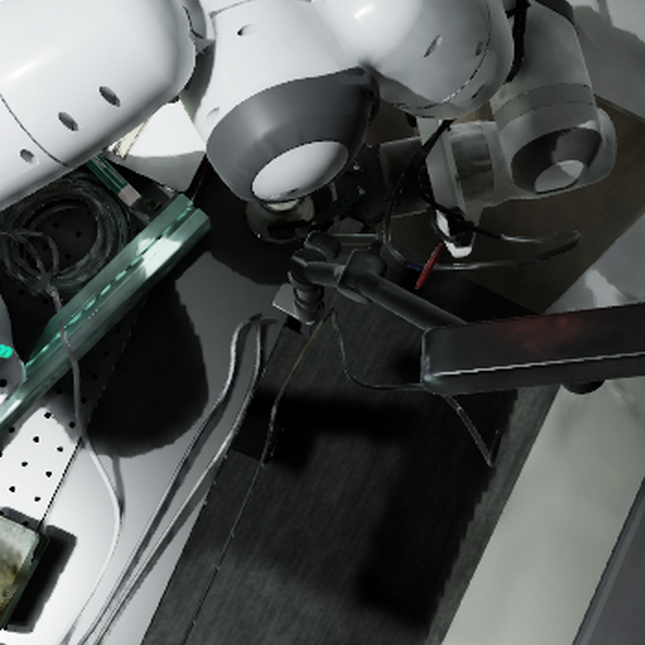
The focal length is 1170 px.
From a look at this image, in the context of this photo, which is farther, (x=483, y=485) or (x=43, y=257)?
(x=483, y=485)

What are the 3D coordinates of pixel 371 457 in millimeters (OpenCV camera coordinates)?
(91, 248, 2154)

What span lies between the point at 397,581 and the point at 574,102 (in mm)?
1254

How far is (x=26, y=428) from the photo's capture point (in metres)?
1.148

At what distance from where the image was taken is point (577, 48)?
3.539ft

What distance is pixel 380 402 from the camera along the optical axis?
2.176 m

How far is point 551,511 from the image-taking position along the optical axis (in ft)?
7.024

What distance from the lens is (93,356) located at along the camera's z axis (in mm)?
1166

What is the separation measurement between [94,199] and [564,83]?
478 millimetres

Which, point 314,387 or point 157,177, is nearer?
point 157,177

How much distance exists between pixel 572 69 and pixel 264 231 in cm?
34.2

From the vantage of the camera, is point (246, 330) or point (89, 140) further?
point (246, 330)

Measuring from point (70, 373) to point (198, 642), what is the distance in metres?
1.047

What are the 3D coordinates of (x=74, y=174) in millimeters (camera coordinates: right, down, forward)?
(-251, -151, 1203)

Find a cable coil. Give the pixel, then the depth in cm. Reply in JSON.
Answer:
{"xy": [70, 187], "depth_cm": 119.2}

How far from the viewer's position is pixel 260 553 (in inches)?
83.11

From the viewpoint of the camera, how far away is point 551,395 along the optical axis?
2.190 meters

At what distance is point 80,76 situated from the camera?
697mm
